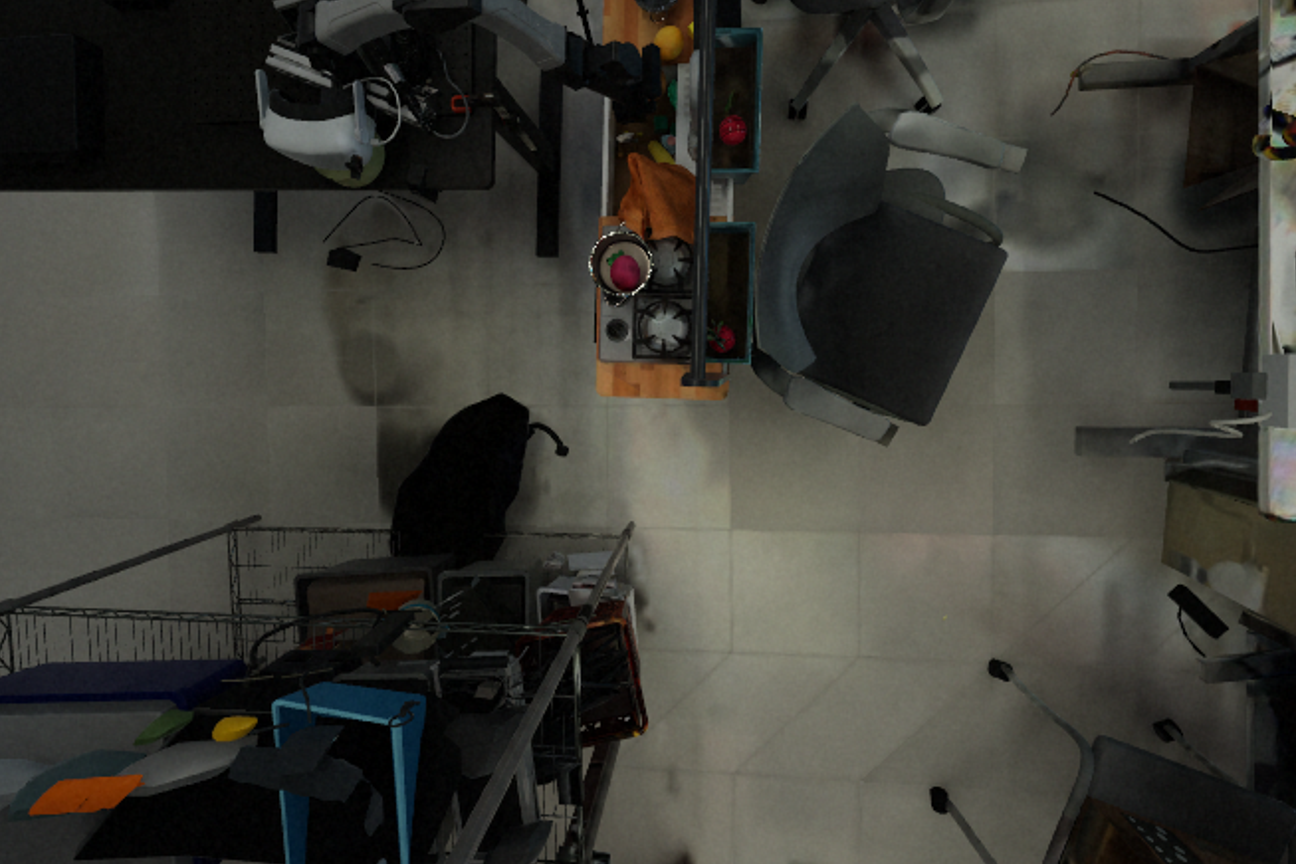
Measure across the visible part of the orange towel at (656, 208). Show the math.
Real size: about 16.2 cm
Opposite edges: (654, 239), (661, 162)
Size in pixels = sqrt((661 - 654)^2 + (239 - 162)^2) = 77 px
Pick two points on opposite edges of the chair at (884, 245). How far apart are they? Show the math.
Real size: about 61.6 cm
Opposite edges: (817, 419), (935, 117)
Size in pixels = sqrt((935 - 817)^2 + (419 - 117)^2) = 324 px
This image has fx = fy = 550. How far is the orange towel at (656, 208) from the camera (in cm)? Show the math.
Depth = focal length * real size / size in pixels = 550 * 16.2 / 77 = 115.7 cm
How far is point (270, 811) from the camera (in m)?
0.96
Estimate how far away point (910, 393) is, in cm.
127.4
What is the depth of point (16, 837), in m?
1.02
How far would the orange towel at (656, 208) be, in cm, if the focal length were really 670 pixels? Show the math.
Depth = focal length * real size / size in pixels = 670 * 16.2 / 77 = 141.0 cm
